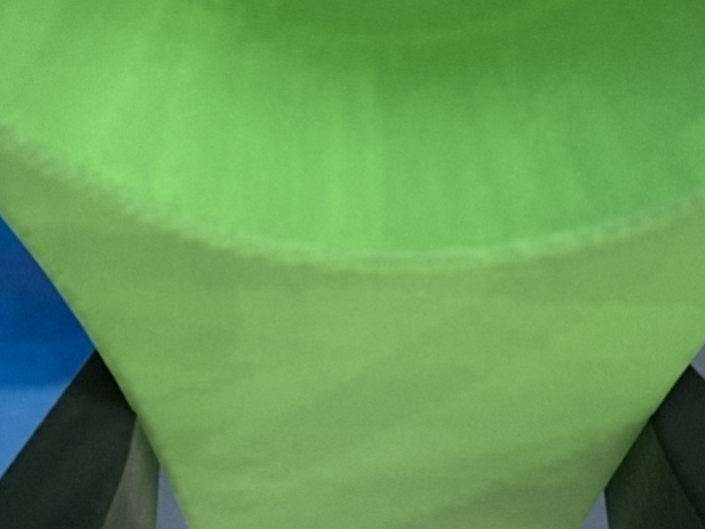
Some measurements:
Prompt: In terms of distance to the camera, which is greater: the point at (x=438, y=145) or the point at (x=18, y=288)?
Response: It's the point at (x=18, y=288).

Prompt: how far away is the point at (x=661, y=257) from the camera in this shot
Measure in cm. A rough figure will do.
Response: 7 cm or so.

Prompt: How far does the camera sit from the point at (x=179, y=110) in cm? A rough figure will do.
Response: Depth: 8 cm.

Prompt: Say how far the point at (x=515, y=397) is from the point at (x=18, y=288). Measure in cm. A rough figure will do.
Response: Roughly 13 cm.

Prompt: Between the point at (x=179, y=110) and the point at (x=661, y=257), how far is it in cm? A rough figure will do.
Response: It's about 4 cm.

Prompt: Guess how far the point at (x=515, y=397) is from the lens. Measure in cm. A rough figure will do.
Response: I'd say 8 cm.

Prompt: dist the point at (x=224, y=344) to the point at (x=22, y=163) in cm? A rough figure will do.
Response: Approximately 2 cm.

